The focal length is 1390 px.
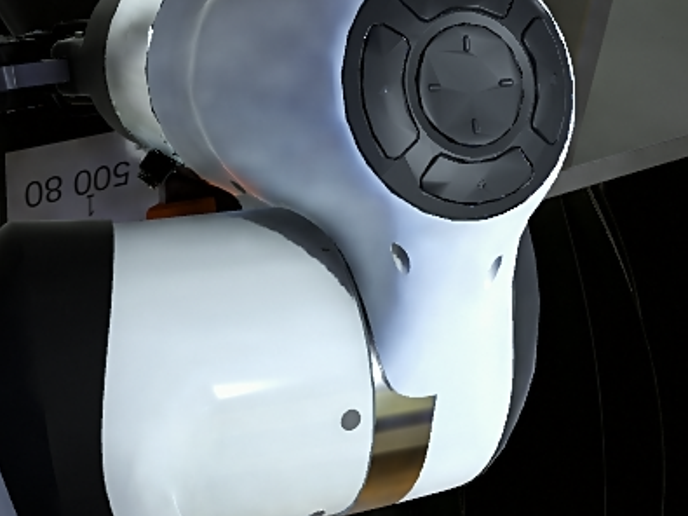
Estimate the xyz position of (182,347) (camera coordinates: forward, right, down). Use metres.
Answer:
(0.368, -0.042, 0.023)

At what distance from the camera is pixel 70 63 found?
0.551m

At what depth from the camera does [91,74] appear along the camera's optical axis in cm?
52.9

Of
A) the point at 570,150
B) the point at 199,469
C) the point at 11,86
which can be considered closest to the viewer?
the point at 199,469

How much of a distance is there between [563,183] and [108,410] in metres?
0.521

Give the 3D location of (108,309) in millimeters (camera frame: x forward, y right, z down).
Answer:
(364, -61, 13)

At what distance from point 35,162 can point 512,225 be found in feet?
1.019

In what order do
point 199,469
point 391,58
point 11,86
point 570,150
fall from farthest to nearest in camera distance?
1. point 570,150
2. point 11,86
3. point 199,469
4. point 391,58

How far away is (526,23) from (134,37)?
6.03 inches

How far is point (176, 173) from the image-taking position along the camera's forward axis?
50.9 centimetres

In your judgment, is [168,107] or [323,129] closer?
[323,129]

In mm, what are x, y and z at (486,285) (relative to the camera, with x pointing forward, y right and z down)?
(385, 40, 7)

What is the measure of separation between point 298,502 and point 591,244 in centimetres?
79.9

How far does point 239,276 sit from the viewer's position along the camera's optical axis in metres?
0.384

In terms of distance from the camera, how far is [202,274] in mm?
381

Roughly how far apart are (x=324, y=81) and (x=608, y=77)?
1.995 feet

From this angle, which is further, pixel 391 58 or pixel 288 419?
pixel 288 419

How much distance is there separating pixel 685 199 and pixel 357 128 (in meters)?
0.925

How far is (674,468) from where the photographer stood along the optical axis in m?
1.288

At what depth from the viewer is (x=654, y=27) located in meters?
0.988

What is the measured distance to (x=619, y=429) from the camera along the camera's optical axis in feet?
3.933

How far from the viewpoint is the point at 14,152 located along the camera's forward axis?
2.005ft
